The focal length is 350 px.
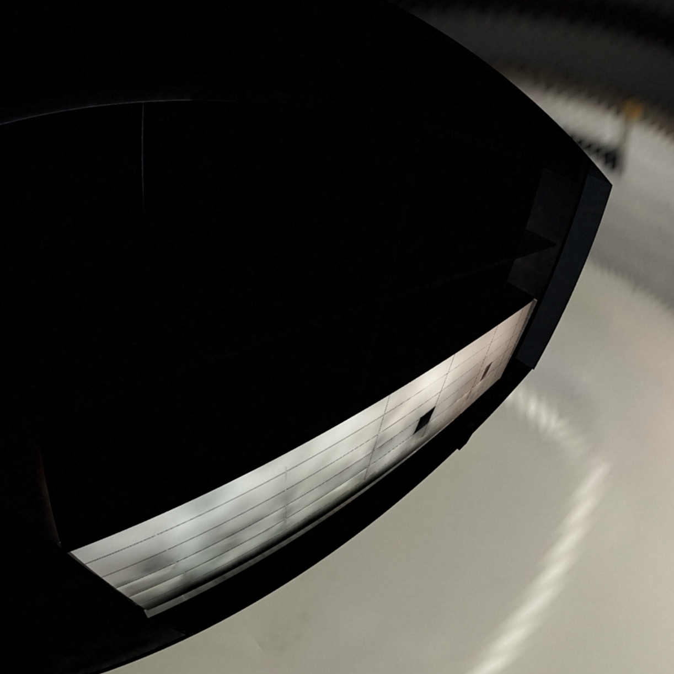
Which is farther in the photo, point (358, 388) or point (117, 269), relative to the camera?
point (358, 388)

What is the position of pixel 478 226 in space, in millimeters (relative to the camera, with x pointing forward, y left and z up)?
(1340, -600, 465)

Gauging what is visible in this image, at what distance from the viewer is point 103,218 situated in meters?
0.548

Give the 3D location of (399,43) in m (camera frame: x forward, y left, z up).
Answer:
(0.415, -0.103, 0.471)

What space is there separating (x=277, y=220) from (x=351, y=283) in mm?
256

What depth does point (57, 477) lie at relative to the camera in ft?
1.976

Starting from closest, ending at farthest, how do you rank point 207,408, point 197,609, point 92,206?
1. point 92,206
2. point 207,408
3. point 197,609

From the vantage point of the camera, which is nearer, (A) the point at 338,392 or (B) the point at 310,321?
(B) the point at 310,321

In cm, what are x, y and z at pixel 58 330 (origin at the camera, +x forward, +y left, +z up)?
(49.6, 50.9, 1.0)

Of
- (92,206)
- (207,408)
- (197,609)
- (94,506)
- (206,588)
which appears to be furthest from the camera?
(197,609)

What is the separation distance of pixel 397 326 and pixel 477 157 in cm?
79.2

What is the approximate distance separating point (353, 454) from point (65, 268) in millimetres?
1034

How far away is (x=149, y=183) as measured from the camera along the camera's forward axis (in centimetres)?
57.8

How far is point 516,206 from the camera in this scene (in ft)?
3.878

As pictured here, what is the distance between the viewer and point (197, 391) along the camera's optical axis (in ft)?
3.070

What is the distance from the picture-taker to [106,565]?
24.05 inches

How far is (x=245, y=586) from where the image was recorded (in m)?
1.578

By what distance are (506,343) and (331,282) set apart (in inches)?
60.70

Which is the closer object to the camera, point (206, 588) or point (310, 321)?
point (310, 321)

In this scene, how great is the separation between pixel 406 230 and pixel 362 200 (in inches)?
21.98

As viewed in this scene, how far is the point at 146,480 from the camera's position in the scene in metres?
0.675

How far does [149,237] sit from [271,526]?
3.172 feet

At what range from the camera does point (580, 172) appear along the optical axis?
1476mm
